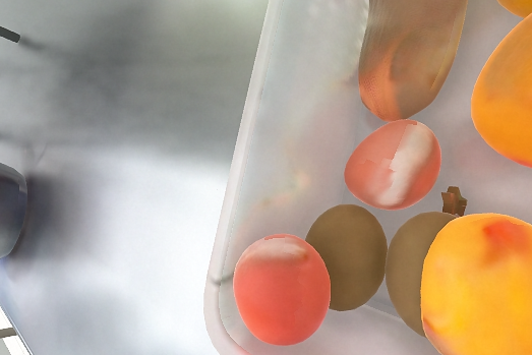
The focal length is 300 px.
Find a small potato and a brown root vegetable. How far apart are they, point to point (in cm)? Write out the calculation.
Small potato: pixel (404, 275), depth ≈ 12.7 cm
Brown root vegetable: pixel (396, 30), depth ≈ 16.1 cm
Gap in the image plane ≈ 12.0 cm
Depth gap = 16.1 - 12.7 = 3.4 cm
Total distance = √(gap in the image plane² + depth gap²) = √(12.0² + 3.4²) = 12.5 cm
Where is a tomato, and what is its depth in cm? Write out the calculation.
Location: (272, 302)
Edge pixels: (281, 234), (281, 345)
Size in pixels = 345 - 234 = 111 px
True size ≈ 4.5 cm
Distance = focal length × true size / size in pixels = 300 × 4.5 / 111 = 12.2 cm
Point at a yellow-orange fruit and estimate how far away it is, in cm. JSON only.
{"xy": [519, 289], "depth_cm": 9.8}
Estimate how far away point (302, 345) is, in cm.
13.5
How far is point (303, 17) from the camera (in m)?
0.16
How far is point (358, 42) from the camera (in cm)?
19.6
